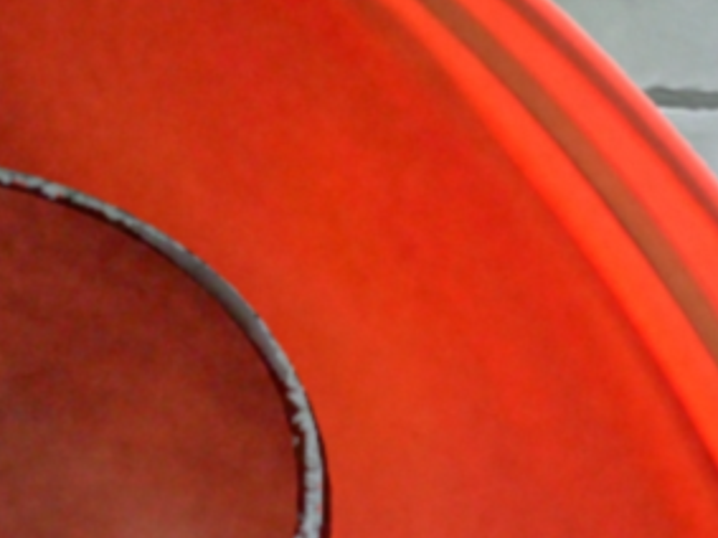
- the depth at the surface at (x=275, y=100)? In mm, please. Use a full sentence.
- The z-distance from the camera to the surface at (x=275, y=100) is 139 mm.
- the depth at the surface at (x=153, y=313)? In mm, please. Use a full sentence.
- The z-distance from the camera to the surface at (x=153, y=313) is 149 mm.
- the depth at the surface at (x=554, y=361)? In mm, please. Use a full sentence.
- The z-distance from the camera to the surface at (x=554, y=361) is 118 mm.
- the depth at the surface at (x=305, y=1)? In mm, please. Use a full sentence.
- The z-distance from the camera to the surface at (x=305, y=1) is 130 mm.
